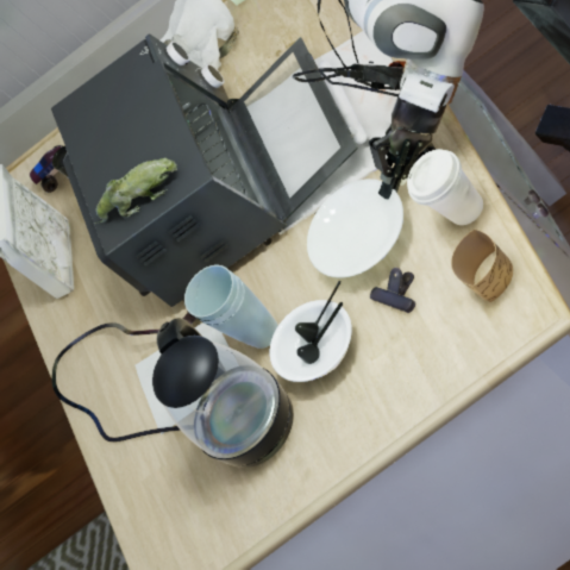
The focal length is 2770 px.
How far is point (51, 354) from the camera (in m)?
4.586
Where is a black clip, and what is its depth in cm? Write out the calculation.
Pixel: (398, 287)
Edges: (390, 306), (402, 273)
Span in the image = √((402 − 390)² + (306 − 273)²) = 35 px
Real span ≈ 5.5 cm
Depth = focal length × real span ÷ span in the image = 2770 × 5.5 ÷ 35 = 435.3 cm
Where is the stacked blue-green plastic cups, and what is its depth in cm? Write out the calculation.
Pixel: (255, 314)
Edges: (232, 337), (260, 301)
Span in the image = √((260 − 232)² + (337 − 301)²) = 46 px
Real span ≈ 7.1 cm
Depth = focal length × real span ÷ span in the image = 2770 × 7.1 ÷ 46 = 427.5 cm
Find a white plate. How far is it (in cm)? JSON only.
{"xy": [369, 218], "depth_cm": 433.3}
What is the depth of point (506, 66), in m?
5.608
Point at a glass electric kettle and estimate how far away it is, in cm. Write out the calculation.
Pixel: (233, 408)
Edges: (158, 359), (278, 440)
Span in the image = √((278 − 158)² + (440 − 359)²) = 145 px
Real span ≈ 22.8 cm
Depth = focal length × real span ÷ span in the image = 2770 × 22.8 ÷ 145 = 435.6 cm
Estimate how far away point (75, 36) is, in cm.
600.2
